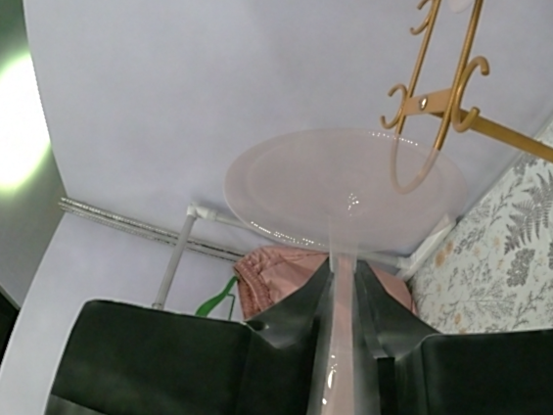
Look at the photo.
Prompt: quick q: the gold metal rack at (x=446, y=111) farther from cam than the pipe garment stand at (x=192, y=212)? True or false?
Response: false

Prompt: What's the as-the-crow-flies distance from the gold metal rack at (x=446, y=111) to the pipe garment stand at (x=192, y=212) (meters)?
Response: ~0.696 meters

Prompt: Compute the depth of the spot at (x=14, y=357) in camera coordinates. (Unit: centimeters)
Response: ~70.2 centimeters

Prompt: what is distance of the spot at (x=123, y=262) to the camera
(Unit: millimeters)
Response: ~914 millimeters

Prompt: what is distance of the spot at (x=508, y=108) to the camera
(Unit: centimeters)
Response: ~50.8 centimeters

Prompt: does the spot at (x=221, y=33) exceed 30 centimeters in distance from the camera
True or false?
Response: true

